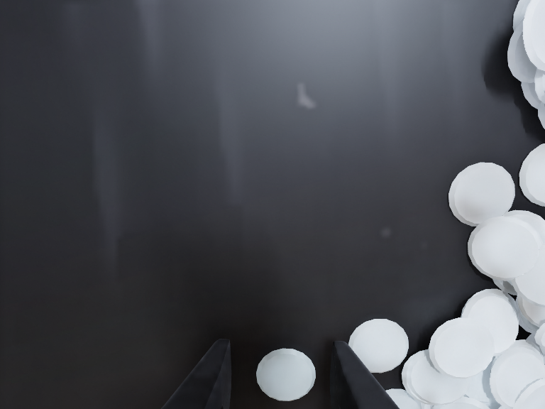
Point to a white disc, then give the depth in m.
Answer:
(277, 369), 0.114 m

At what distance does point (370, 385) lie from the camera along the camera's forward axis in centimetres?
8.1

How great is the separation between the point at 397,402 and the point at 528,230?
0.056 meters

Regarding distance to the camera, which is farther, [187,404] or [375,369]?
[375,369]

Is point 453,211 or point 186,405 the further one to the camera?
point 453,211

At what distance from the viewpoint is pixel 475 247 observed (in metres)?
0.105

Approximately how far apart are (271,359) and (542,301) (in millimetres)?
67

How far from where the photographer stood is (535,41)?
0.084 meters

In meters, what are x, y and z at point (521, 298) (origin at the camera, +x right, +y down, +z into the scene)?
(0.060, 0.023, 0.104)

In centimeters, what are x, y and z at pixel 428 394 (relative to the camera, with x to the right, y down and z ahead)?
(4.0, 4.9, 11.1)

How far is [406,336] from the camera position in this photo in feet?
0.369

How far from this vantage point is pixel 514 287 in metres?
0.104

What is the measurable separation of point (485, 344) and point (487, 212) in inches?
1.25

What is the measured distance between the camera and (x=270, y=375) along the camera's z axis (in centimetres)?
11.4

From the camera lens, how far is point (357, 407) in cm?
7.5

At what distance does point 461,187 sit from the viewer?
10.3cm
